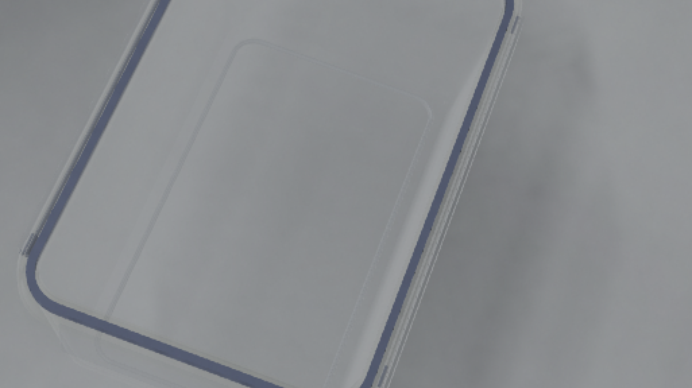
Q1. How much distance separates the camera from the surface at <78, 18> (cm)? Round it.
A1. The depth is 72cm.

Q2. In this photo, does the surface at <455, 224> lie less than 49cm from the point the shot was taken from? Write 1 for yes and 0 for no.
A2. 0

Q3. Please tell me the depth of the surface at <43, 350> as seen from the camera. Measure in cm. Round it.
A3. Its depth is about 64cm.

Q4. Along the viewing direction, how far away is the surface at <12, 200> (cm)? Round it.
A4. Depth: 67cm.

Q5. what is distance of the surface at <606, 383> to the camera
Measure in cm. Round it.
A5. It's about 66cm away.

Q6. Let me check the distance from the surface at <43, 350> to the surface at <606, 383>. Measure in cm. Round it.
A6. Just about 22cm.

Q7. How far back from the lens is the surface at <631, 275> (cm)? Round it.
A7. Roughly 69cm from the viewpoint.

